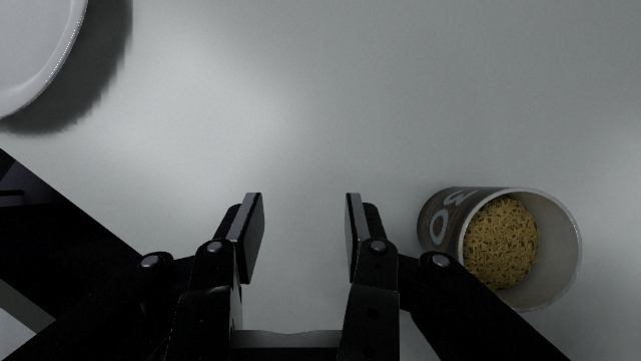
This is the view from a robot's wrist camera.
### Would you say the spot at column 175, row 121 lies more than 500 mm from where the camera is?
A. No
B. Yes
A. No

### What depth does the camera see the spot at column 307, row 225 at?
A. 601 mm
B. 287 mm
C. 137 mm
B. 287 mm

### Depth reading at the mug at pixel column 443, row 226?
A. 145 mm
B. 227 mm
B. 227 mm

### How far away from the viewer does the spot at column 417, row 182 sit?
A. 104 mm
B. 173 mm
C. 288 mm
C. 288 mm

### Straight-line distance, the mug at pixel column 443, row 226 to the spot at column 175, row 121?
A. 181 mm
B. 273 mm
B. 273 mm

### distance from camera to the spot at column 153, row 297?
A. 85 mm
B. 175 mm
A. 85 mm

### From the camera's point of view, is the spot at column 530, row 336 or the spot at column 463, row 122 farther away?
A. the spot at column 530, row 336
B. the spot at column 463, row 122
B. the spot at column 463, row 122

